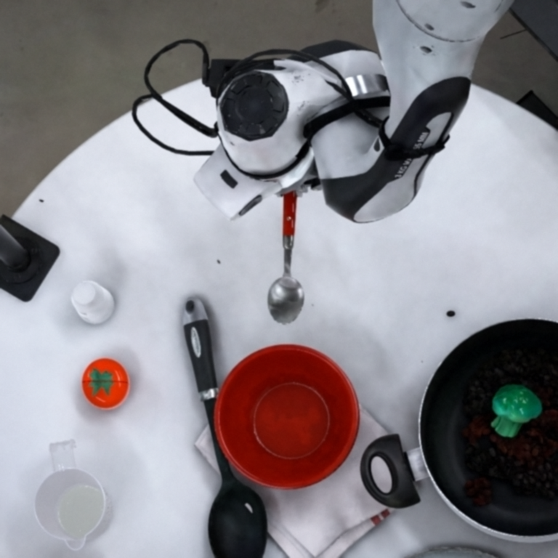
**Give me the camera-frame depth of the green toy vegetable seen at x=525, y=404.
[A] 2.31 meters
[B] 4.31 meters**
[A] 2.31 meters

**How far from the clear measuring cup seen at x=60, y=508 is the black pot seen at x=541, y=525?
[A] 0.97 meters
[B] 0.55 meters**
[B] 0.55 meters

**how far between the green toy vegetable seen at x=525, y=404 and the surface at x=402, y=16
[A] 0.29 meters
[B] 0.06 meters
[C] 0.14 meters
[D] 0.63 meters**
[D] 0.63 meters

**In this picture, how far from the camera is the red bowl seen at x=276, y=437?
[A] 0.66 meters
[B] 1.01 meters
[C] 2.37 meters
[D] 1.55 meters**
[C] 2.37 meters

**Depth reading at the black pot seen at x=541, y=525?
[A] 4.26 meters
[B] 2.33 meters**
[B] 2.33 meters

